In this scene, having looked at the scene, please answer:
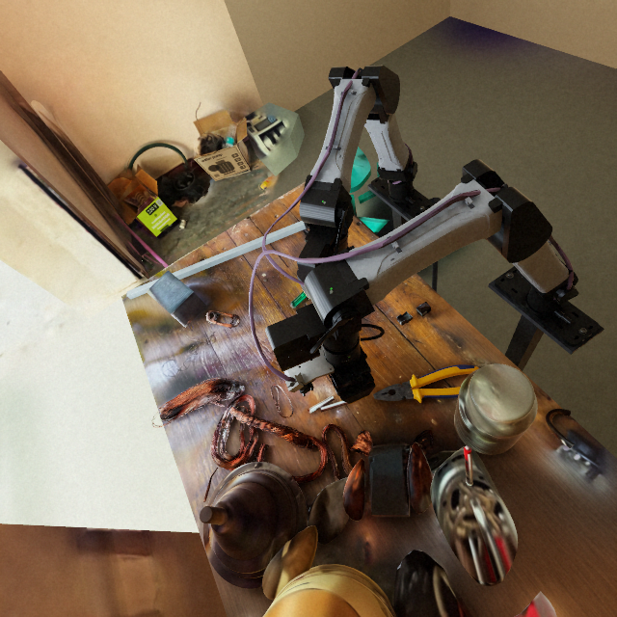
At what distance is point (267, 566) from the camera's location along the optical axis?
0.626 m

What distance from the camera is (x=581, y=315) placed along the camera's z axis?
0.744 metres

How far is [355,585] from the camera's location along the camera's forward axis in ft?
1.804

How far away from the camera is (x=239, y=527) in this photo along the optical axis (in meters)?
0.587

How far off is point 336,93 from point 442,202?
1.049 ft

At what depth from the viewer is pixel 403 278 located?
18.47 inches

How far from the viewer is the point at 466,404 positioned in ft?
1.878

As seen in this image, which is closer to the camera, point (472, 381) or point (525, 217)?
point (525, 217)

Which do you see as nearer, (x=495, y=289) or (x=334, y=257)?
(x=334, y=257)

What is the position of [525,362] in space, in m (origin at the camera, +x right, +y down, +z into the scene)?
(0.578, 0.142, 1.004)

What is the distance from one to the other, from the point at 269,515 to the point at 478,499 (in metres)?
0.335

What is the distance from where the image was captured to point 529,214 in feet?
1.403

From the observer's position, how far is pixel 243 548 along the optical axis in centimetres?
60.6

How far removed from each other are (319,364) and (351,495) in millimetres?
244

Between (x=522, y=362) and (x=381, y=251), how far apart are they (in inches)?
29.20

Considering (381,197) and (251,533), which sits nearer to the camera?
(251,533)

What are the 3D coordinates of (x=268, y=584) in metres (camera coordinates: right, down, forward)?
(-0.065, 0.446, 0.610)
